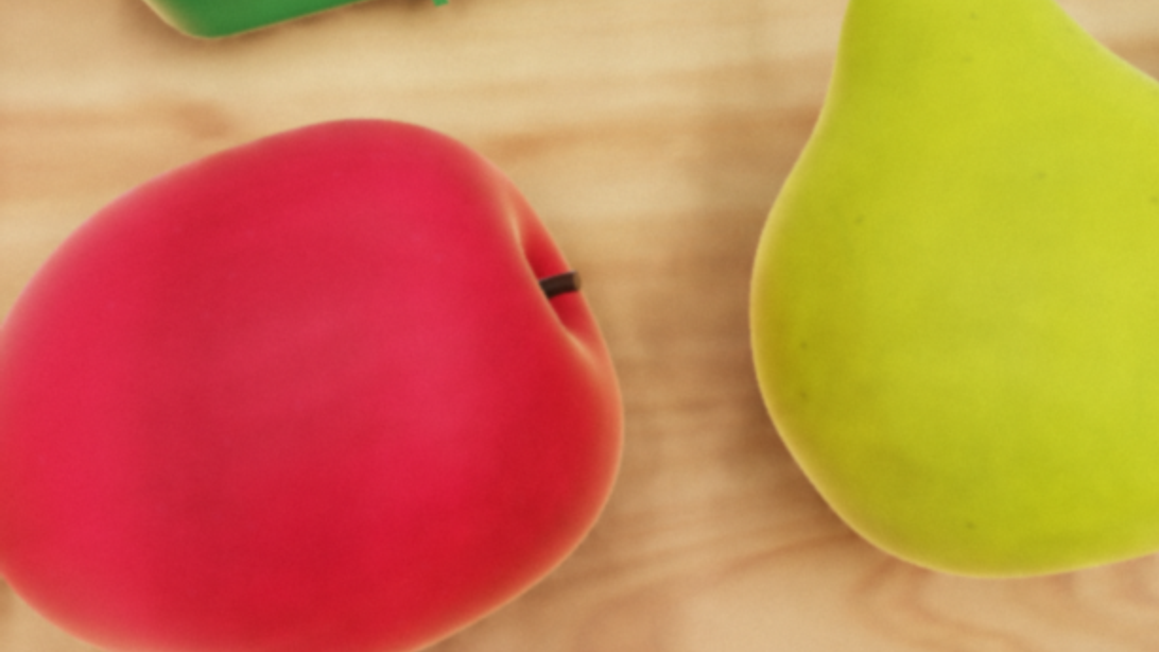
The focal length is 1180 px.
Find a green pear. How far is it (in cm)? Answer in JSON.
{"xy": [982, 212], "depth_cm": 12.4}
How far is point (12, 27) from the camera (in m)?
0.215
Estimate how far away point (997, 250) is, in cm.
12.3
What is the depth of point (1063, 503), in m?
0.124
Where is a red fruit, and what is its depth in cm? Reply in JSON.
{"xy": [267, 424], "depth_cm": 12.2}
